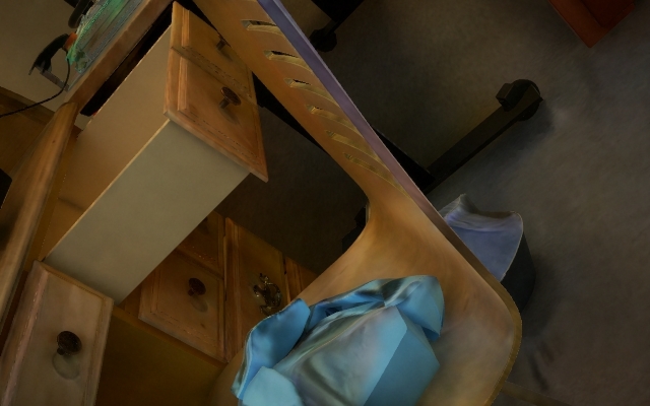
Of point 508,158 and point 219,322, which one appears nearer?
point 219,322

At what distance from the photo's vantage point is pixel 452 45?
1.874m

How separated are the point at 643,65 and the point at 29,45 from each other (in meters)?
2.010

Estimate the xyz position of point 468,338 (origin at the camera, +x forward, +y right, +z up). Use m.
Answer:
(0.693, 0.148, -0.140)

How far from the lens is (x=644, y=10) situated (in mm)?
1383

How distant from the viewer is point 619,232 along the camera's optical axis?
114.1cm

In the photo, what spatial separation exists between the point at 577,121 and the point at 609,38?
0.213m

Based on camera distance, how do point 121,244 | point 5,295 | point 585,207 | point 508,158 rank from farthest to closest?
point 508,158
point 585,207
point 121,244
point 5,295

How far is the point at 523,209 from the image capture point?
4.381 feet

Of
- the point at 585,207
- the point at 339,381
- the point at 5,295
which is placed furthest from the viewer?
the point at 585,207

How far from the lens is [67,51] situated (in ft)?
4.260

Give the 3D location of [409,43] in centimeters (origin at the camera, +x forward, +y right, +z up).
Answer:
(206.8, 26.1, 49.2)

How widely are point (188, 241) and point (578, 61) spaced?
3.011 feet

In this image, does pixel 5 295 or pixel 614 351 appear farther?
pixel 614 351

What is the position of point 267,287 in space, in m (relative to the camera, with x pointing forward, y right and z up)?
(1.198, -0.102, -0.151)

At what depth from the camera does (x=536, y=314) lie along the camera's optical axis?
3.862ft

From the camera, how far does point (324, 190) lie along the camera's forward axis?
197.0 cm

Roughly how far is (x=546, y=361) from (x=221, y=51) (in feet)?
2.370

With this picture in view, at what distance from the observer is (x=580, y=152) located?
1.304m

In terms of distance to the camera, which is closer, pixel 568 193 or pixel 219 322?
pixel 219 322

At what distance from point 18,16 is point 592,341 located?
2.274m

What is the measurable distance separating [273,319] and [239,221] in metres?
1.513

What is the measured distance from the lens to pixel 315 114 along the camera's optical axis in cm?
79.2
